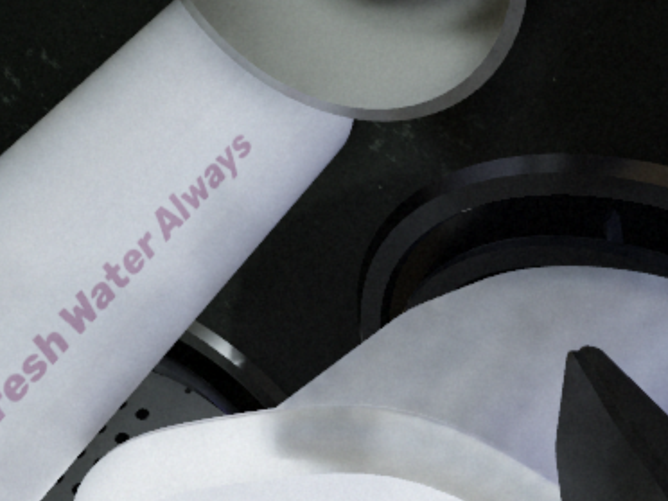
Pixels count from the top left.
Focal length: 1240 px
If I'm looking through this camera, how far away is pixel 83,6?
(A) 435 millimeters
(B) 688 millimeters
A
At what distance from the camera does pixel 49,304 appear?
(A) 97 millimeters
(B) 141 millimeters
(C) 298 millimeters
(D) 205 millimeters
C
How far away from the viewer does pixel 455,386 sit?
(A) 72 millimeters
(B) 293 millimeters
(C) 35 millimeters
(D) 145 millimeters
B
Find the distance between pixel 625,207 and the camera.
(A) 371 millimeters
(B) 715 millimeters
A
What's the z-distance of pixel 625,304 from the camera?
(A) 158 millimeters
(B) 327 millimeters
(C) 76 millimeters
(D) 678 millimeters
B
